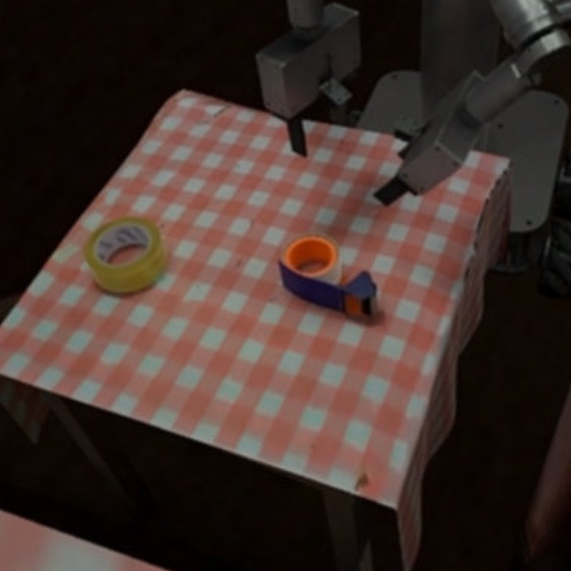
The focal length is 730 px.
What's the depth of the spot at (332, 253) in this frame? -> around 1012 millimetres
What's the depth of the large yellow tape roll located at (124, 233) in this frame? -> around 1113 millimetres
What's the depth of the spot at (545, 187) in this frame? -> around 1557 millimetres
What's the depth of the spot at (542, 215) in this frame? -> around 1510 millimetres
What's the depth of the spot at (519, 229) in this frame? -> around 1494 millimetres
What's the depth of the spot at (68, 422) in this frame? -> around 1204 millimetres
If I'm looking through this camera, how far away is the spot at (317, 253)? -> around 1055 millimetres
